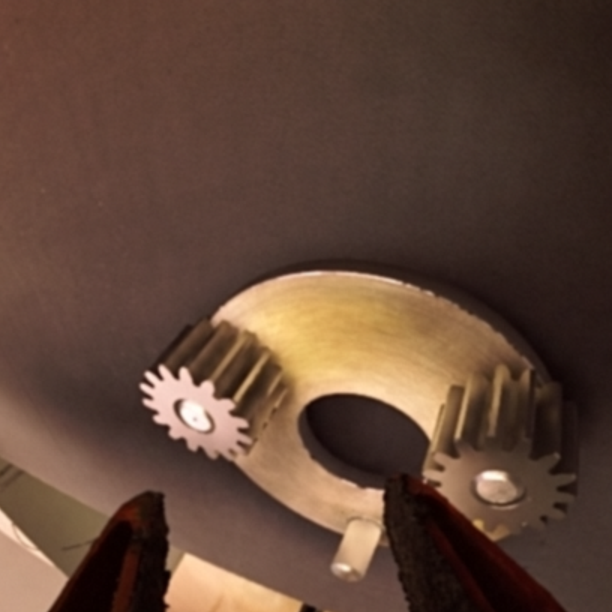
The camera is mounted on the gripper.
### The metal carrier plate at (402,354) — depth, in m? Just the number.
0.133

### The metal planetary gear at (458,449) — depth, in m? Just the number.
0.108

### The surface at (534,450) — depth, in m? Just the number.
0.103

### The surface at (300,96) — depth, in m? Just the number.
0.110

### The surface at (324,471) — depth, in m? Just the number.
0.179

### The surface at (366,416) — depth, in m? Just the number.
0.164

